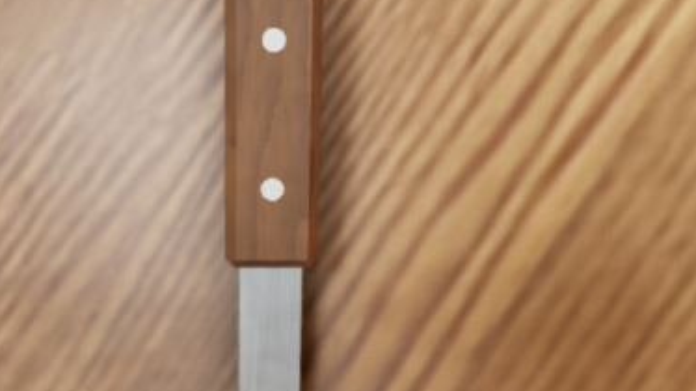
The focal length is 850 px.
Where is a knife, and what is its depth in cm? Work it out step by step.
Location: (272, 82)
Endpoints: (229, 261), (314, 261)
Size in the image = 314 − 229 = 85 px
True size ≈ 1.5 cm
Depth = focal length × true size ÷ size in the image = 850 × 1.5 ÷ 85 = 15.0 cm
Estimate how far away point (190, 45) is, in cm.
15.9
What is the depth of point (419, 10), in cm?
15.8
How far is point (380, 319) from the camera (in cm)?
16.6
